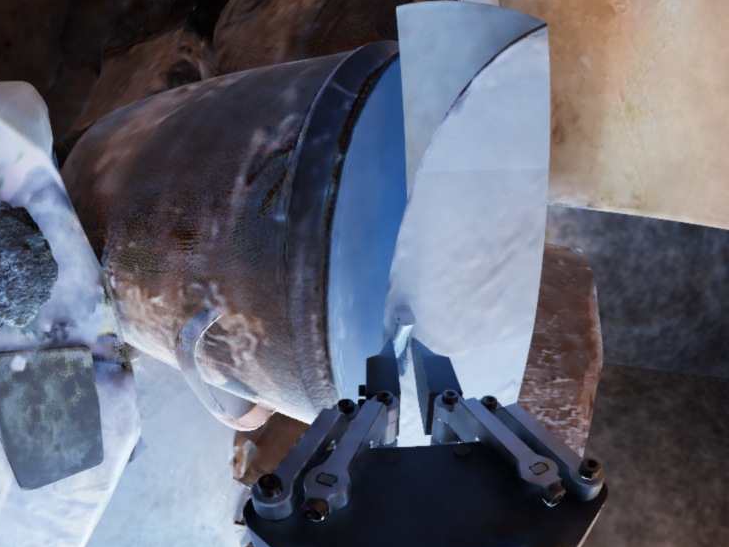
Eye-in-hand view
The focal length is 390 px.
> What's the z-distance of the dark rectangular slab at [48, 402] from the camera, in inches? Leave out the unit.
10.9
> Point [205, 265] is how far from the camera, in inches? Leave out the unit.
10.5
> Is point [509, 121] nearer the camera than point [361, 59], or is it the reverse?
point [509, 121]
